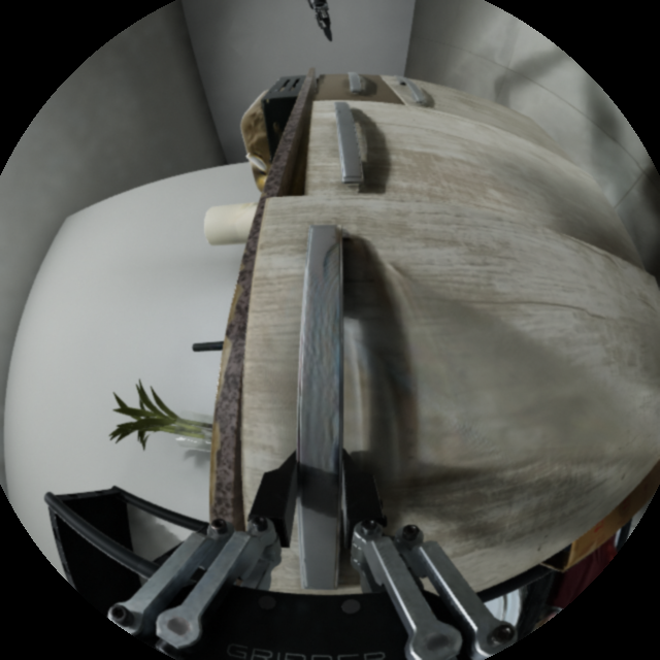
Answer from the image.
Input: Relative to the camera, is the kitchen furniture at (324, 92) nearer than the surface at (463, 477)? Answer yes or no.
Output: no
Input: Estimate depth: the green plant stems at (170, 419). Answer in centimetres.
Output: 41.2 cm or so.
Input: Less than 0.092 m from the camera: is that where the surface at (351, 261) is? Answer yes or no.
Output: no
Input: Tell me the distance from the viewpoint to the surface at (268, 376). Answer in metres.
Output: Around 0.144 m.
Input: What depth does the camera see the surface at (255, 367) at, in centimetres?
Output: Around 14.5 cm.
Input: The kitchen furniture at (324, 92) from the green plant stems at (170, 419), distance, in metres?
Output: The distance is about 0.733 m.
